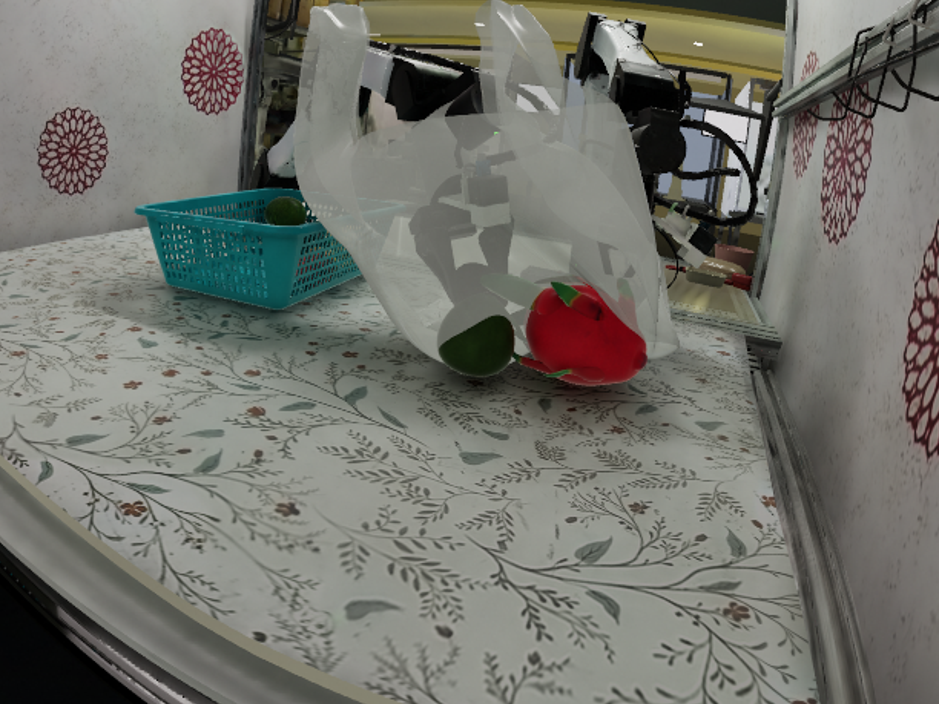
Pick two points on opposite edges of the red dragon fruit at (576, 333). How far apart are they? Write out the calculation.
Real size: about 11.6 cm
Opposite edges: (529, 316), (647, 361)
Apparent size = sqrt((647 - 529)^2 + (361 - 316)^2) = 126 px
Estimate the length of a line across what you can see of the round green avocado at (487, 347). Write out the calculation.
Real size: about 6.5 cm
Opposite edges: (451, 368), (513, 333)
Apparent size = sqrt((513 - 451)^2 + (368 - 333)^2) = 71 px
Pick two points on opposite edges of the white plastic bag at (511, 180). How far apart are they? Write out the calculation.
Real size: about 27.8 cm
Opposite edges: (300, 191), (641, 174)
Apparent size = sqrt((641 - 300)^2 + (191 - 174)^2) = 341 px
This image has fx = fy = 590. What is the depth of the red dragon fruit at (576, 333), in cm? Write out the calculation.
Distance = focal length * real size / apparent size = 590 * 11.6 / 126 = 54.3 cm
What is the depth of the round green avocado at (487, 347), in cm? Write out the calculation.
Distance = focal length * real size / apparent size = 590 * 6.5 / 71 = 54.0 cm
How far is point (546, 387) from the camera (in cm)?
54.1
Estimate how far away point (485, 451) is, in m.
0.415
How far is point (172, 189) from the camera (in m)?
1.228
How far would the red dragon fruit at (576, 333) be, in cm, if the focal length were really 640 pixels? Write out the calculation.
Distance = focal length * real size / apparent size = 640 * 11.6 / 126 = 58.9 cm
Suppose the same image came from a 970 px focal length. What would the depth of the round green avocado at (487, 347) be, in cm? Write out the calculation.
Distance = focal length * real size / apparent size = 970 * 6.5 / 71 = 88.8 cm
